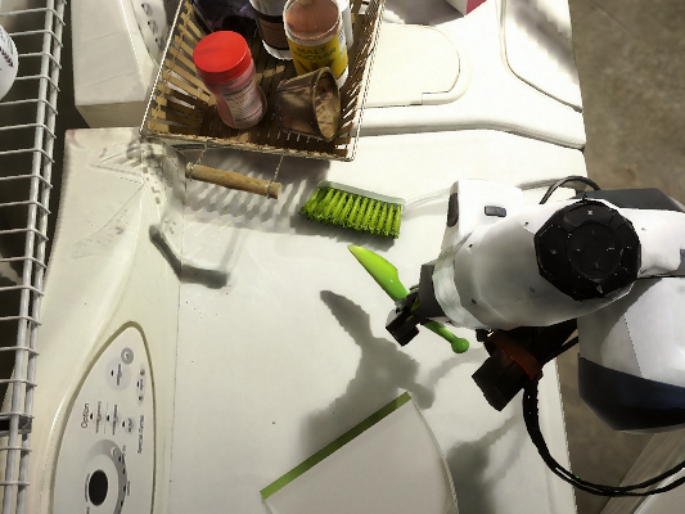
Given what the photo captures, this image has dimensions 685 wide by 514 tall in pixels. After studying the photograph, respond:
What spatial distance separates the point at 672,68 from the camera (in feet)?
6.595

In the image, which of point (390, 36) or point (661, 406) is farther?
point (390, 36)

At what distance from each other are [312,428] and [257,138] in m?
0.384

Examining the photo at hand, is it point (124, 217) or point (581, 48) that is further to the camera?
point (581, 48)

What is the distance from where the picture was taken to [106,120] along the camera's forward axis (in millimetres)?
955

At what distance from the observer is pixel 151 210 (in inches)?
34.93

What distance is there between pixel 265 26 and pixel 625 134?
4.420 feet

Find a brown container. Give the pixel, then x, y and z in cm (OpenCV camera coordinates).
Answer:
(318, 113), at (-3.2, -18.8, 94.3)

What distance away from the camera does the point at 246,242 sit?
922 mm

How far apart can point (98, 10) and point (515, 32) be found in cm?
57.0

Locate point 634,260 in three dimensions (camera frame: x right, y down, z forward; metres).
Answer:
(0.191, 0.002, 0.466)

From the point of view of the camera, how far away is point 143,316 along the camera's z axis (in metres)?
0.838

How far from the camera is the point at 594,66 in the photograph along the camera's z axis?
2034mm

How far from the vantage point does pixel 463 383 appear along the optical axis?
84.0cm

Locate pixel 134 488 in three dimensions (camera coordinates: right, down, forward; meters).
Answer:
(-0.223, 0.248, 0.773)

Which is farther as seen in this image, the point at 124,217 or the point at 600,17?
the point at 600,17

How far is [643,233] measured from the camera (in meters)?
0.485

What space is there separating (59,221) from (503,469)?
596 millimetres
